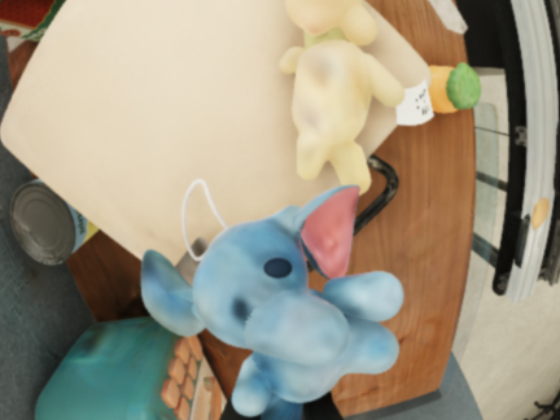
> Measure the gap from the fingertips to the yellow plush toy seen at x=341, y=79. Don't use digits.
one hundred twenty-three millimetres
